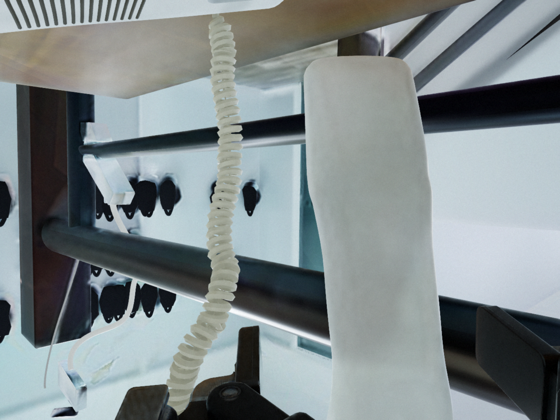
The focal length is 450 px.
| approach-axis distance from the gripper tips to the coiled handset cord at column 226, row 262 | 5.1 cm |
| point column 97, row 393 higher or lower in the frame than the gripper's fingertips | lower |
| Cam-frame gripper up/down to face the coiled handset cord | up |
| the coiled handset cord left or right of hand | left |
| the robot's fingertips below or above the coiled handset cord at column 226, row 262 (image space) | below |
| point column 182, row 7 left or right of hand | left |
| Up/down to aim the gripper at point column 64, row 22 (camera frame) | up |
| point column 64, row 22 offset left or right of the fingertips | left 11.9 cm |
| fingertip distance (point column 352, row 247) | 3.0 cm |
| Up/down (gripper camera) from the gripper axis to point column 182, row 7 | up |
